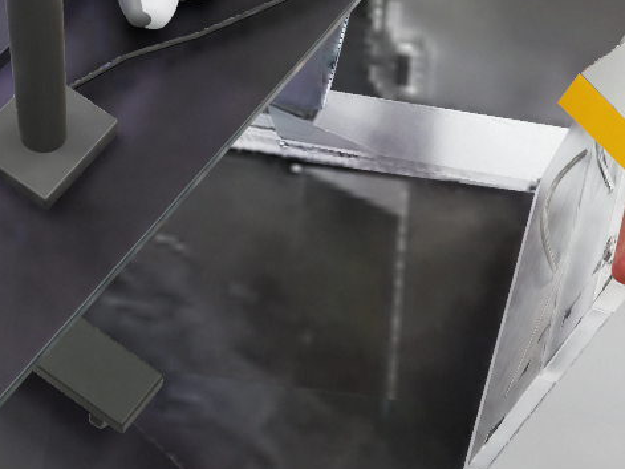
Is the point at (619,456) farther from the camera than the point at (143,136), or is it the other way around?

the point at (619,456)

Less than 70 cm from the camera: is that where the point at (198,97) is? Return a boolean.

false

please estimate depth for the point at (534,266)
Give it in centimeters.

151.3 cm

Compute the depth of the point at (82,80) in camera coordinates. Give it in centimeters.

86.1 cm

